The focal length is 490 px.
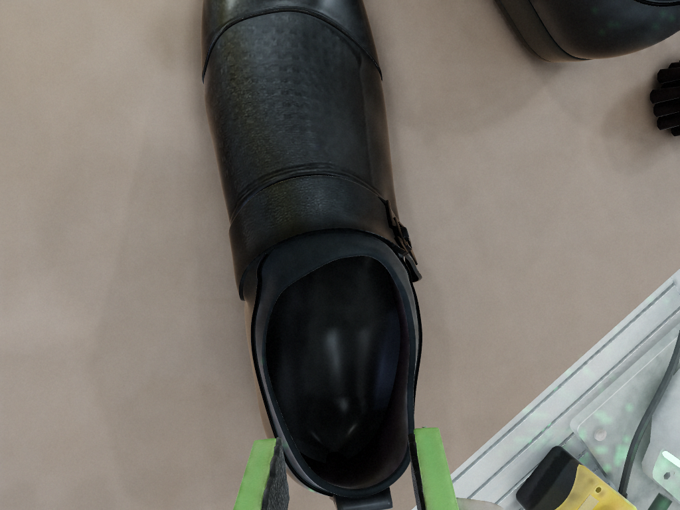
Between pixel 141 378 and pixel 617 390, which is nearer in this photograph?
pixel 141 378

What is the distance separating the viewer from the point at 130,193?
0.239m

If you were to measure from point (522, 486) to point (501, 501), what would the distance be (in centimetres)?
2.7

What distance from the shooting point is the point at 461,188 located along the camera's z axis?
0.285m

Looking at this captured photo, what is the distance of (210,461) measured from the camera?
277 millimetres

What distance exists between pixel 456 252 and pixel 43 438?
0.805 ft

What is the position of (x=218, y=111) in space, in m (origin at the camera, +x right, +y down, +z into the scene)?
(-0.050, -0.058, 0.198)

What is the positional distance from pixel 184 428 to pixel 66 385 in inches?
2.53

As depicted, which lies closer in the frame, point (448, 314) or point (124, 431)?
point (124, 431)

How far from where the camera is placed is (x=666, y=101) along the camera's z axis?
1.004 ft

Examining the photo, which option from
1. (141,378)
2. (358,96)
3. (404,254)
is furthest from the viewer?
(141,378)

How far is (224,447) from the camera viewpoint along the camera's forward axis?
0.278m

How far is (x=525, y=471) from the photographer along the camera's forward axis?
0.513 meters

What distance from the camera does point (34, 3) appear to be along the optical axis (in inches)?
8.41

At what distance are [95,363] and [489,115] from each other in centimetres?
25.3

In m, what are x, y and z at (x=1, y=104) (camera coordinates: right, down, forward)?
(-0.151, -0.067, 0.218)

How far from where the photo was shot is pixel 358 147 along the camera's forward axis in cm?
20.1
